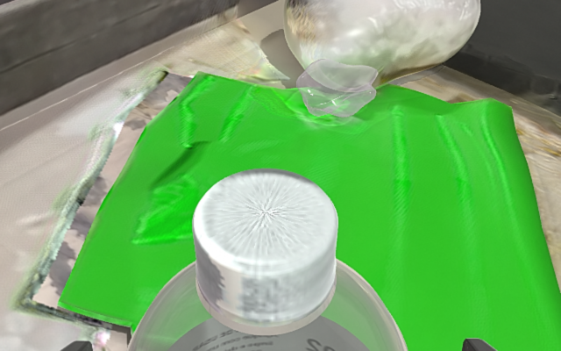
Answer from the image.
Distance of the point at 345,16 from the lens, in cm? 52.6 cm
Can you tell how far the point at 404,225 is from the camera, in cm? 43.0 cm
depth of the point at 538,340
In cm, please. 36.5 cm
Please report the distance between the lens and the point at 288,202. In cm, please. 13.0 cm
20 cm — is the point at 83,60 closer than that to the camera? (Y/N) N
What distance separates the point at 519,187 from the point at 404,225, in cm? 9.6 cm
